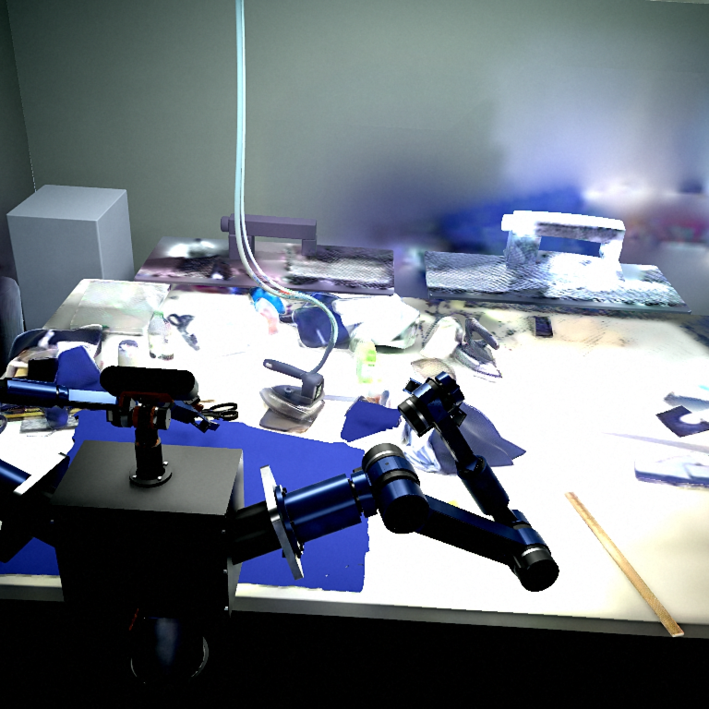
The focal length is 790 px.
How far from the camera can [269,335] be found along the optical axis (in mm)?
2801

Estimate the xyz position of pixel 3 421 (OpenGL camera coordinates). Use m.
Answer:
(-0.992, -0.189, -2.221)

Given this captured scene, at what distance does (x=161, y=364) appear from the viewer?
2.58m

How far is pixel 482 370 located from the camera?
262.3 centimetres

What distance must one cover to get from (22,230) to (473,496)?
9.218 ft

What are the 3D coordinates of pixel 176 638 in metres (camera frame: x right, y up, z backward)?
(-0.329, -0.526, -1.457)

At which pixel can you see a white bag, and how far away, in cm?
(386, 310), 279.4 cm

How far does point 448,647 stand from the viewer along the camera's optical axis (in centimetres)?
257.5

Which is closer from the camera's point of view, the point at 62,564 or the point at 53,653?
the point at 62,564

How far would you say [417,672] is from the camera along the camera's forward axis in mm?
2484

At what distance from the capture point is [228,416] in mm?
2311

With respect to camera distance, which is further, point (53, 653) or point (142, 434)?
point (53, 653)

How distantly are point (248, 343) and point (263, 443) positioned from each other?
1.907 ft

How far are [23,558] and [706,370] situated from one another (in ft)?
7.32

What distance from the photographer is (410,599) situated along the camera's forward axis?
68.81 inches

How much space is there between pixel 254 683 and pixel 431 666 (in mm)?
560

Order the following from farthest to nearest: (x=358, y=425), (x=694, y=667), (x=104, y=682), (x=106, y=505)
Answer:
(x=694, y=667), (x=104, y=682), (x=358, y=425), (x=106, y=505)

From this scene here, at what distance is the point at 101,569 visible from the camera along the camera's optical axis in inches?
52.46
